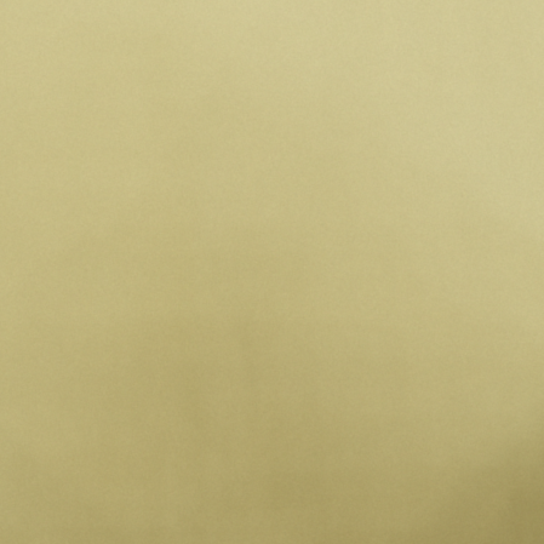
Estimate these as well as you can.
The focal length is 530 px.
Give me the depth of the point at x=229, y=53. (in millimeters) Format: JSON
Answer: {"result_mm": 42}
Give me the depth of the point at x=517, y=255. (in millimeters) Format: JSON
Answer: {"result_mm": 39}
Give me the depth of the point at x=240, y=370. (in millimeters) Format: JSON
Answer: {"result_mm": 36}
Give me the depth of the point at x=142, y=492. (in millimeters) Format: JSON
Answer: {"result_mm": 35}
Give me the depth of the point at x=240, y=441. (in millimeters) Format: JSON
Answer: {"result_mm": 35}
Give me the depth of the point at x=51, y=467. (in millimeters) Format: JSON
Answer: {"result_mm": 35}
